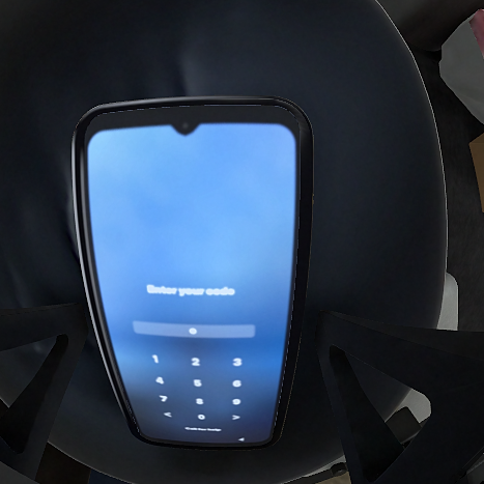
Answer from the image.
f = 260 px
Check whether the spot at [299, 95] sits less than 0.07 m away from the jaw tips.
no
